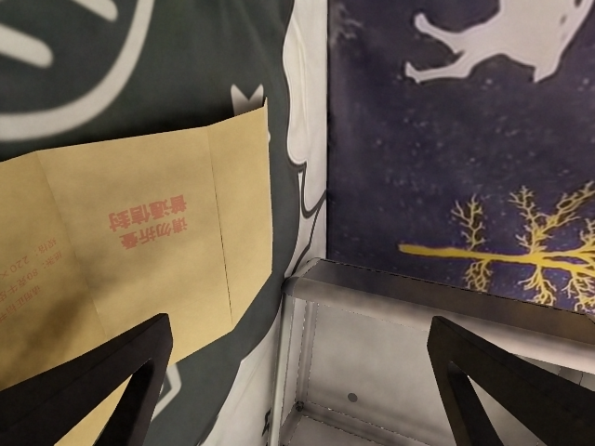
[request] depth of the spot at pixel 210,15
A rough figure will do. Tell me briefly.
[reply] Maybe 16 cm.
[request] nearer the camera? the spot at pixel 29,21 or the spot at pixel 333,303
Answer in a sentence.
[reply] Pretty sure it's the spot at pixel 29,21.
[request] I need to know: is the spot at pixel 356,38 over 20 cm from the camera?
[reply] Yes
[request] Who's farther from the camera here, the spot at pixel 186,21 or the spot at pixel 551,227? Answer in a sentence.
[reply] It would be the spot at pixel 551,227.
[request] Estimate the true distance between the spot at pixel 469,293 and the spot at pixel 333,303. A rough figure will do. Answer in a sentence.
[reply] It's about 14 cm.
[request] Could you estimate how far the spot at pixel 469,293 is from the camera? A rough figure will do. Answer in a sentence.
[reply] That's 32 cm.
[request] If you stretched a string from the spot at pixel 29,21 straight to the spot at pixel 356,38, how long would it be? A rough figure will do. Tell me briefly.
[reply] Approximately 29 cm.
